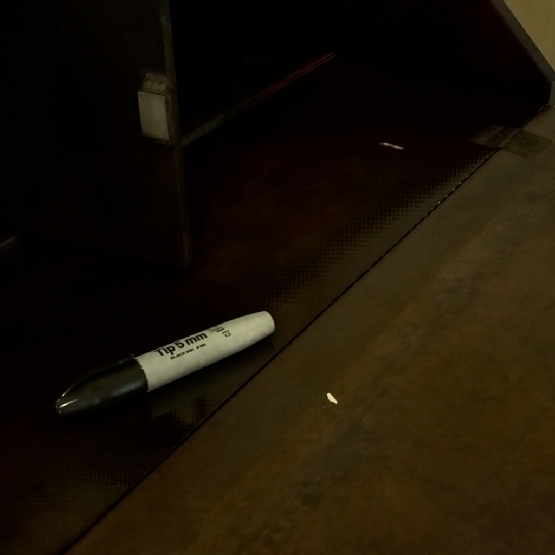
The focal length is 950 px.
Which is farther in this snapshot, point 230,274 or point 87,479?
point 230,274

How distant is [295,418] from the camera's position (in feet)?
1.695

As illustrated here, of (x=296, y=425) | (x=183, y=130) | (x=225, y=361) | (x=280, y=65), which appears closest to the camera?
(x=296, y=425)

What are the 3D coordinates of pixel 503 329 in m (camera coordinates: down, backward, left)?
(0.032, -0.590, -0.140)

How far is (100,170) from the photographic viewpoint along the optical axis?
606 millimetres

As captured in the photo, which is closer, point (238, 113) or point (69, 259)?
point (69, 259)

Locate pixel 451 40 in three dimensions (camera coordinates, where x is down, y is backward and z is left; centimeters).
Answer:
(-21.5, -86.4, -15.8)

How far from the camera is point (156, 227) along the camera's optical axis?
0.614m

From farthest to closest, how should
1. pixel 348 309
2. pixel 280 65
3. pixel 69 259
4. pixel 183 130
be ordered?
1. pixel 280 65
2. pixel 183 130
3. pixel 69 259
4. pixel 348 309

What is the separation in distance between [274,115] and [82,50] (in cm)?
29.2

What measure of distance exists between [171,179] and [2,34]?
0.134 meters

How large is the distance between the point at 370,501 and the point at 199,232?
262 mm

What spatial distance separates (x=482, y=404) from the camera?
0.537 m

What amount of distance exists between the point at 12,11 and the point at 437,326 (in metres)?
0.318

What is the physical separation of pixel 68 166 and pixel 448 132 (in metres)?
0.334

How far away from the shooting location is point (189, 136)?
0.796 m

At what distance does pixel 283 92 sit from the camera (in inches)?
34.36

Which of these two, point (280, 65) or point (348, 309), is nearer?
point (348, 309)

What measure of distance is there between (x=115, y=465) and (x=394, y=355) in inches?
7.02

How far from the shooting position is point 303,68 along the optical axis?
2.996 feet

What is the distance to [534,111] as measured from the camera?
823 millimetres

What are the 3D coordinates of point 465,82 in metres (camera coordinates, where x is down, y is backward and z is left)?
(-0.180, -0.876, -0.173)

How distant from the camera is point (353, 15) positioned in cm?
91.1
